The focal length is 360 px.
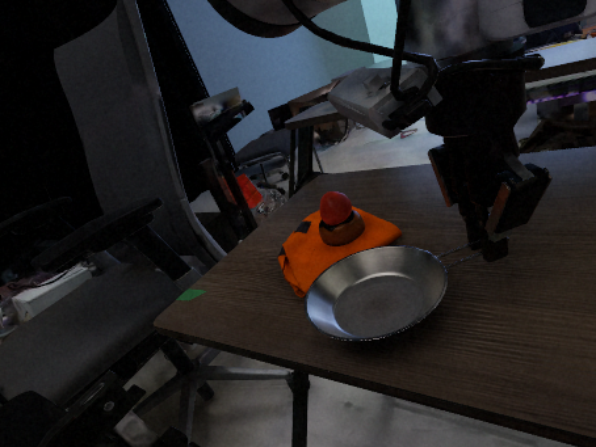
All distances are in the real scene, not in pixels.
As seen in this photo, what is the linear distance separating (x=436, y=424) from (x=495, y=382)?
2.650 ft

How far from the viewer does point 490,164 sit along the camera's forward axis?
10.35 inches

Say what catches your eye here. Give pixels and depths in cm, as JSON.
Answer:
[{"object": "grey office chair", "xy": [110, 311], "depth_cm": 98.1}, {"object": "black orange clamp", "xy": [84, 431], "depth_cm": 25.2}, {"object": "red rounded toy", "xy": [338, 211], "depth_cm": 45.3}, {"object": "silver metal pan", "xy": [410, 283], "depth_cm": 35.4}]

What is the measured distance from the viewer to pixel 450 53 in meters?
0.233

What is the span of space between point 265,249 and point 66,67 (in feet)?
3.076

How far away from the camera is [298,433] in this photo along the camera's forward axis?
0.754 metres

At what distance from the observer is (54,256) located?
2.178 feet

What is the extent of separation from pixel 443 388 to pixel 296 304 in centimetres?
19.5

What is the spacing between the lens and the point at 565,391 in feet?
0.732

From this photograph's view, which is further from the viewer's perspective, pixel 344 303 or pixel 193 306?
pixel 193 306

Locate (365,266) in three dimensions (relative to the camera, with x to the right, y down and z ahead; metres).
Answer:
(0.075, 0.049, 0.390)

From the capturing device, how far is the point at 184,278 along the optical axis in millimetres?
869

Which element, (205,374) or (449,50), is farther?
(205,374)

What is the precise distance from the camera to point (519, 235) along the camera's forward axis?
14.92 inches

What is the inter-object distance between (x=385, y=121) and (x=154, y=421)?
4.625 ft

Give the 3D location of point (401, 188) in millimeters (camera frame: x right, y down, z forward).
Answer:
(172, -57, 590)

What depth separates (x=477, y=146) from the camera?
272 millimetres

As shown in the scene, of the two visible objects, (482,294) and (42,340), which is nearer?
(482,294)
